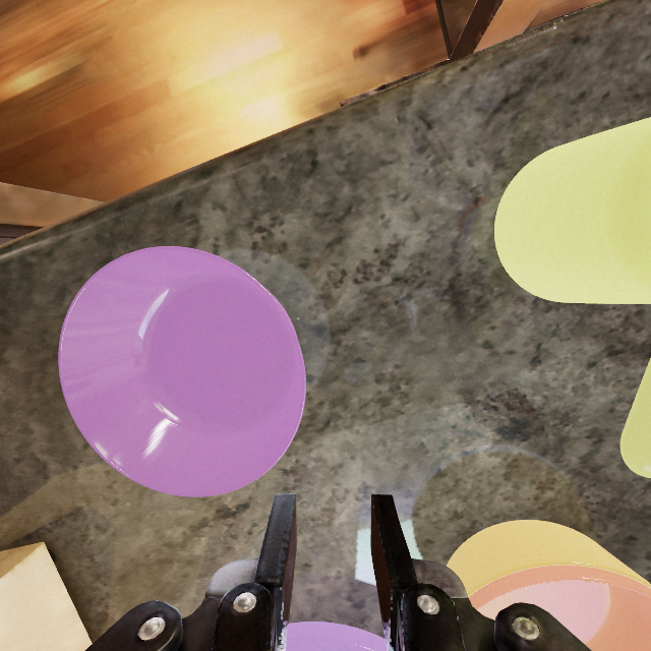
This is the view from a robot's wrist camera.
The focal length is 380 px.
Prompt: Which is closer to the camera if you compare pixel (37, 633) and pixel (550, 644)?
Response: pixel (550, 644)

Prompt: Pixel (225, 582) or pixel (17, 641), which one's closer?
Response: pixel (225, 582)

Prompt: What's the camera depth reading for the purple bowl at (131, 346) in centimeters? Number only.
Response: 21.8

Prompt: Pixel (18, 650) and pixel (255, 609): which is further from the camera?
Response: pixel (18, 650)

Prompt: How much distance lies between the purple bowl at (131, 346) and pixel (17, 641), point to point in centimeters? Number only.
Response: 19.0

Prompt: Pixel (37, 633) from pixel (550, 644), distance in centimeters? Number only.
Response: 30.5

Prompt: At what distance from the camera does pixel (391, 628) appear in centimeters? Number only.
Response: 9.3

